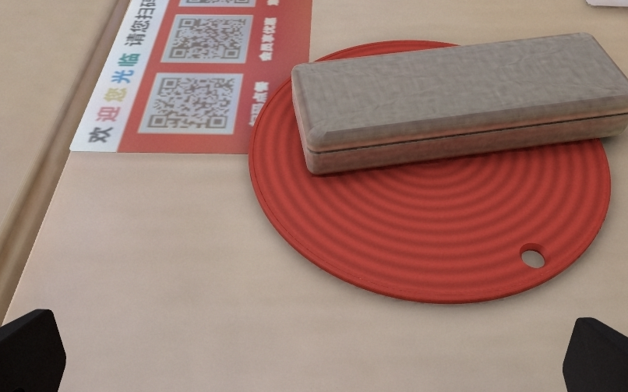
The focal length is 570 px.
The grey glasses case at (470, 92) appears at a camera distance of 275 mm.
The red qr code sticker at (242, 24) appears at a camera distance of 365 mm.
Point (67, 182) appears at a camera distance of 280 mm.
